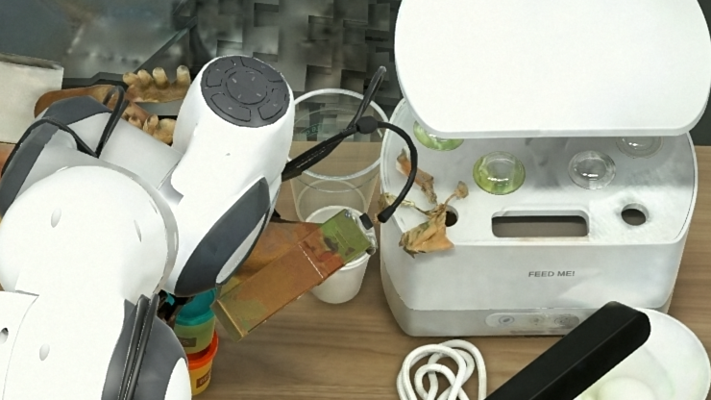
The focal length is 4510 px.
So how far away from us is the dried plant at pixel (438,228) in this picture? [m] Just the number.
3.62
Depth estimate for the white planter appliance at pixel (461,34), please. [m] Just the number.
3.54
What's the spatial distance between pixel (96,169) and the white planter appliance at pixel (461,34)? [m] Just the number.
0.55
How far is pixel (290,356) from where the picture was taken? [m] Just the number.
3.72
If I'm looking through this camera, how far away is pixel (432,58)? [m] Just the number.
3.52
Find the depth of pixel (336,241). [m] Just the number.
3.47
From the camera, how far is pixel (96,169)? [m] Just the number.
3.07
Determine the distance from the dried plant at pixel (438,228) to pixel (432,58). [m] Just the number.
0.17
